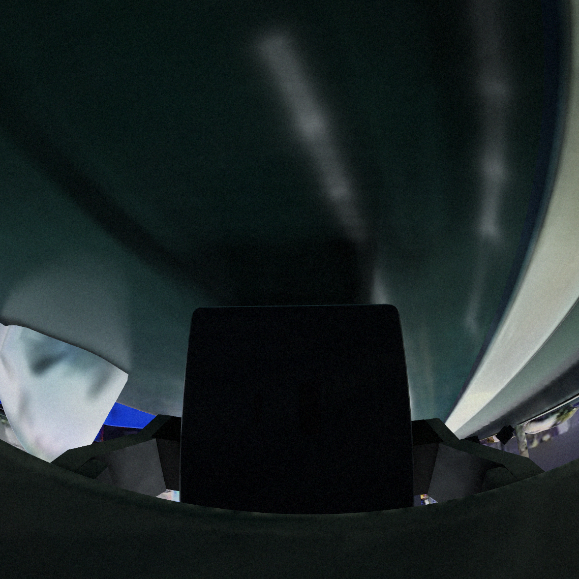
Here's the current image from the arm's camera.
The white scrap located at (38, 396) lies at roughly 12.8 cm from the camera.
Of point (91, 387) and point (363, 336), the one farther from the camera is point (91, 387).
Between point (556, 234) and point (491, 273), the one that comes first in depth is point (556, 234).
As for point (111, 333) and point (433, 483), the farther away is point (111, 333).
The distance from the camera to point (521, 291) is 9.5 cm.
